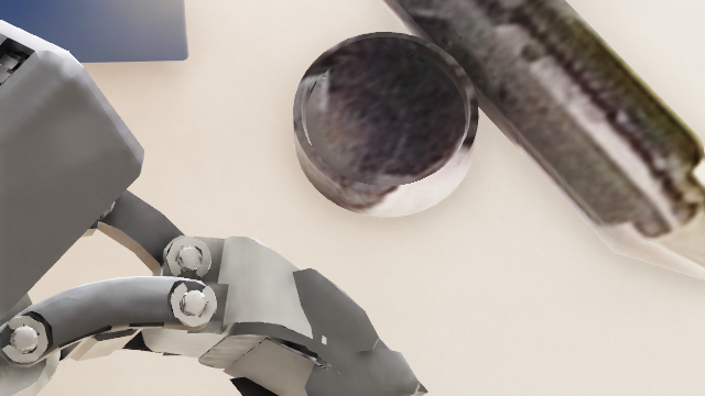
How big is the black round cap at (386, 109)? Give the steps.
Real size ~ 4.5 cm
Endpoints: (386, 32), (386, 217)
Size in pixels = 217 - 32 = 185 px
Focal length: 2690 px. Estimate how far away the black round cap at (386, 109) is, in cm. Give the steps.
Distance = focal length * real size / size in pixels = 2690 * 4.5 / 185 = 65.4 cm
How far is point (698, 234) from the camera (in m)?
0.619
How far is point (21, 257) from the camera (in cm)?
42.2
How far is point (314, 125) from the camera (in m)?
0.636
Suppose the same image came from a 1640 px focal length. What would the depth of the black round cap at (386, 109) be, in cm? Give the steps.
Distance = focal length * real size / size in pixels = 1640 * 4.5 / 185 = 39.9 cm
